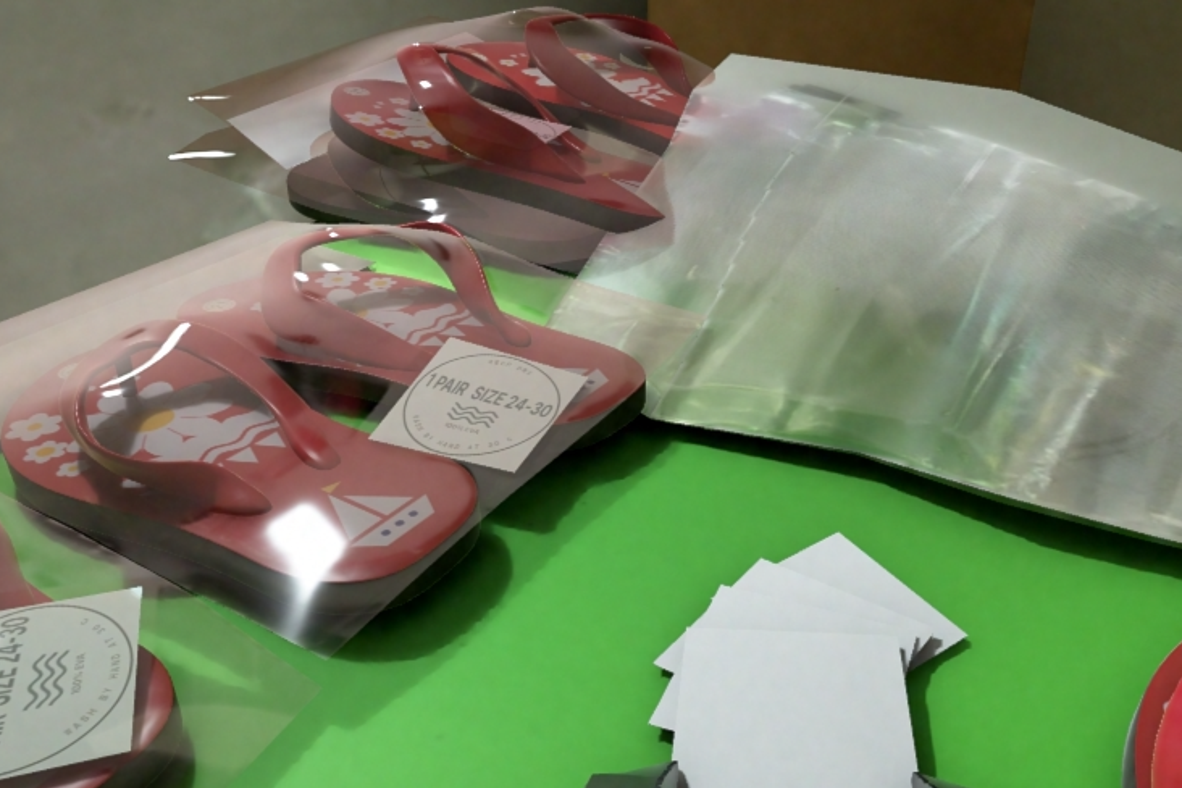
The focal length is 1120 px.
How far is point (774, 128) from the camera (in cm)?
48.2
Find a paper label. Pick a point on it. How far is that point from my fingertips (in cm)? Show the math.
Where the fingertips would meet: at (793, 783), depth ~ 23.0 cm
Paper label: at (759, 717), depth ~ 24.3 cm
Ahead = object depth - fingertip depth = 24.3 - 23.0 = 1.3 cm
Right of the fingertips ~ -0.6 cm
Down from the fingertips ~ -1.0 cm
Total distance = sqrt(ahead**2 + right**2 + down**2) = sqrt(1.3**2 + (-0.6)**2 + (-1.0)**2) = 1.7 cm
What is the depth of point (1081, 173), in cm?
50.3
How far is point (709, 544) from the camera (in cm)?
30.4
